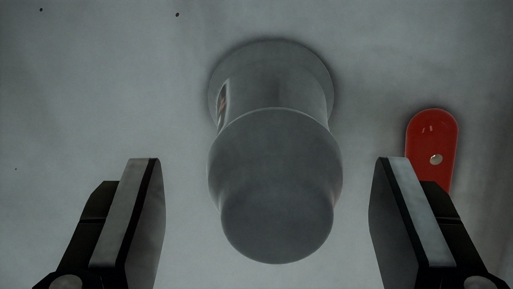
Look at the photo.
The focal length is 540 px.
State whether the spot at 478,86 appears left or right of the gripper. right
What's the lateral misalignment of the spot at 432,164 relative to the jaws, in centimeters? 6.0 centimeters to the right, approximately.
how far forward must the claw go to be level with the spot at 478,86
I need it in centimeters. 6.4 centimeters forward.
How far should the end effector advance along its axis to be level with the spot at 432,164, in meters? Something like 0.052 meters.
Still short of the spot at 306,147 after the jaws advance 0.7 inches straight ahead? no
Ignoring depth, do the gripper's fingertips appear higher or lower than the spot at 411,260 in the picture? In the picture, the gripper's fingertips appear higher than the spot at 411,260.
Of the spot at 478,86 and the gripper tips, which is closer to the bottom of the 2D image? The gripper tips are closer to the bottom edge than the spot at 478,86.
